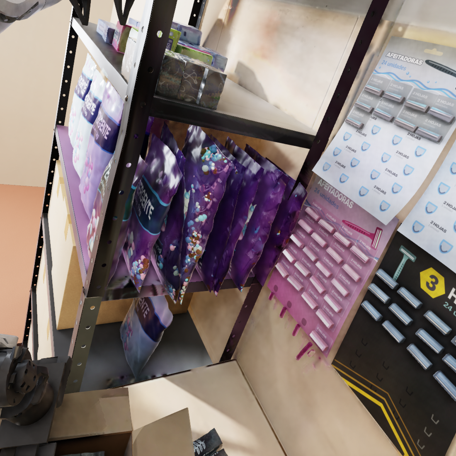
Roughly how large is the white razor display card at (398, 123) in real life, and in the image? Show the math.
Actual size ~ 29.8 cm
Edges: (353, 201), (445, 45)
Size in pixels = sqrt((445 - 353)**2 + (201 - 45)**2) = 181 px
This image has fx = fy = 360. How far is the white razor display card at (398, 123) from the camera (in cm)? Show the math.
Distance = focal length * actual size / size in pixels = 360 * 29.8 / 181 = 59.3 cm
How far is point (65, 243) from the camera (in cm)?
100.4
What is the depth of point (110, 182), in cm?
59.1
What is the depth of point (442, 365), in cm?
54.7
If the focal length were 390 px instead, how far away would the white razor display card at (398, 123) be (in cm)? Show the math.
Distance = focal length * actual size / size in pixels = 390 * 29.8 / 181 = 64.2 cm
